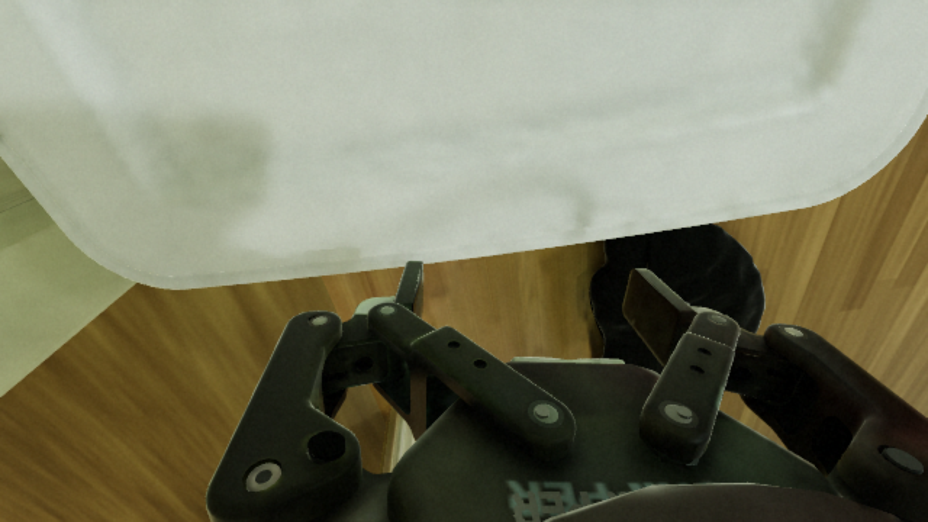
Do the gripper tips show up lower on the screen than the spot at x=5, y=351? No.
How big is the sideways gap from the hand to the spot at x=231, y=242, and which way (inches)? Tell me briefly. 5.5 in to the left, approximately.
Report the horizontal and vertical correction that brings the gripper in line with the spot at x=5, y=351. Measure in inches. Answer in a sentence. Shift it 10.7 in to the left and 2.1 in down.
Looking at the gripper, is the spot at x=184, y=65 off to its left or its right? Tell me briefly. left
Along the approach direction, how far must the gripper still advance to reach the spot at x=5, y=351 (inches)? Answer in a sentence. It's 0.7 in.
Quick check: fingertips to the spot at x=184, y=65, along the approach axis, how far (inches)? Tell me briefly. Roughly 0.7 in ahead of the tips.
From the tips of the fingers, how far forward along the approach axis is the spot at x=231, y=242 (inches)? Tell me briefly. 0.9 in more.
